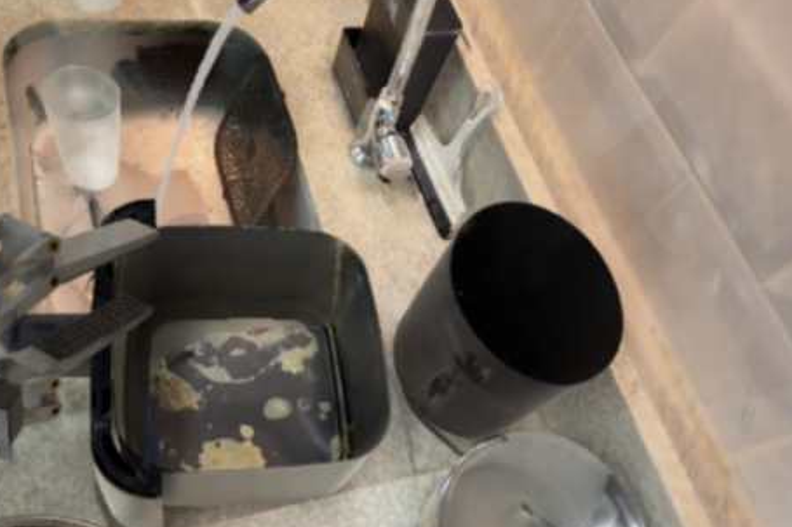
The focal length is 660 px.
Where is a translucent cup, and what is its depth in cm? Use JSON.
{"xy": [77, 87], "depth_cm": 76.7}
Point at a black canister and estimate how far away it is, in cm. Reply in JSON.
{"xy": [495, 371], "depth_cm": 47.6}
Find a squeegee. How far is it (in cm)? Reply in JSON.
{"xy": [429, 150], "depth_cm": 73.3}
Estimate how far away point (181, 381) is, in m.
0.57
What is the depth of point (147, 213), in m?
0.50
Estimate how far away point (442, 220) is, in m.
0.71
